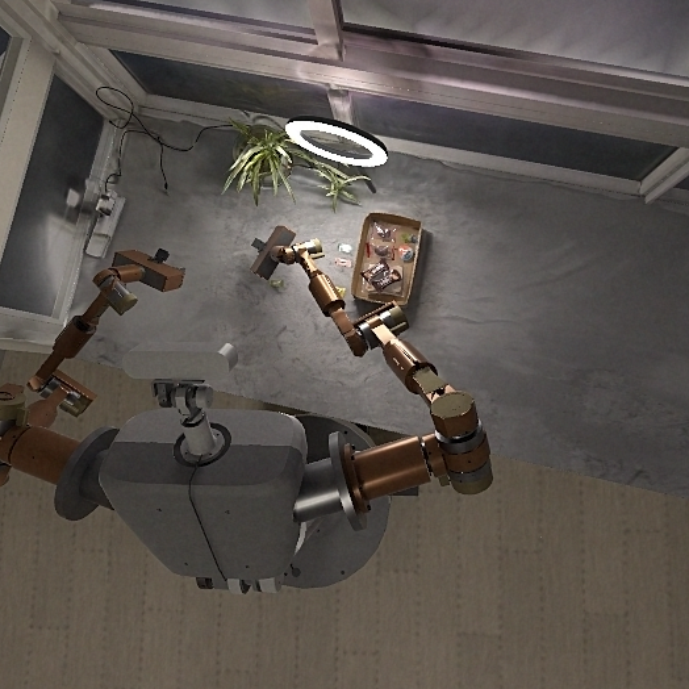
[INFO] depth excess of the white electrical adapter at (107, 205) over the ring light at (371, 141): 0.47 metres
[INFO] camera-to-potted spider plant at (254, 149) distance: 1.52 metres
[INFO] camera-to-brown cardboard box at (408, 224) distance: 1.65 metres
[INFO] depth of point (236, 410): 0.94 metres
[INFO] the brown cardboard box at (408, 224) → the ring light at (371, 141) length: 0.43 metres
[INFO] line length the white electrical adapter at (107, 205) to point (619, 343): 1.61 metres
